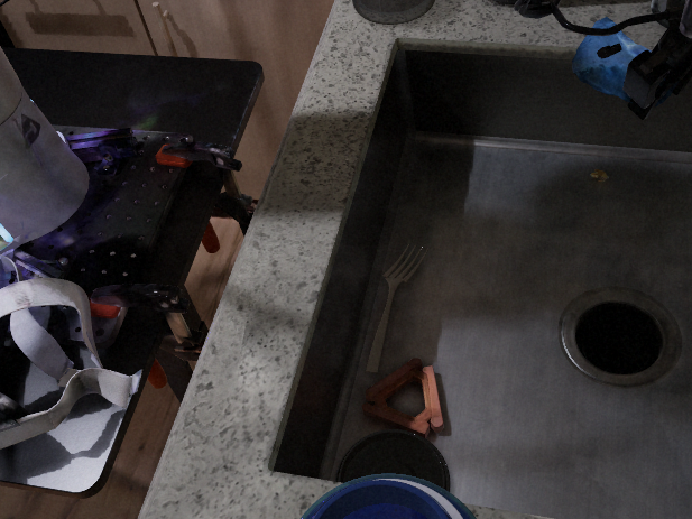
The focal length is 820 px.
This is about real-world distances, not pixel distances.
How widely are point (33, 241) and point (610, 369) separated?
65.9 cm

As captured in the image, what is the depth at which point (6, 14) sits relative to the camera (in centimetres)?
156.0

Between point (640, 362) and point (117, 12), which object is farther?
point (117, 12)

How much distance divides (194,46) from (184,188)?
2.011 ft

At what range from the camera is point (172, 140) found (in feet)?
3.381

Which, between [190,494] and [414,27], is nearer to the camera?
[190,494]

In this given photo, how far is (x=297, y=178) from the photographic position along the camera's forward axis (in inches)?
32.41

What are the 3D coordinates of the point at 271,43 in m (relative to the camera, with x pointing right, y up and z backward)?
(-0.131, 0.384, -1.471)

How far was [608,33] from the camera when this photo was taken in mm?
600

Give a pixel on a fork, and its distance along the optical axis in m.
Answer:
[381,330], 0.876 m

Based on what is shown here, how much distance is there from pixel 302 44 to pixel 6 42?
23.60 inches

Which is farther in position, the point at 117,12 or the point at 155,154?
the point at 117,12

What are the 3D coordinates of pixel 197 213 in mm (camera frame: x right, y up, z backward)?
(-173, 54, -970)

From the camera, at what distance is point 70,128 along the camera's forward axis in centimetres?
106.6

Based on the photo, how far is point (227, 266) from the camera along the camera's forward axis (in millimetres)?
1872

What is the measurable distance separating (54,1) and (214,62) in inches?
21.57

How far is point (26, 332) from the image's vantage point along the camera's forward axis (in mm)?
819

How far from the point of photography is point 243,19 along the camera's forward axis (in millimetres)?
1444
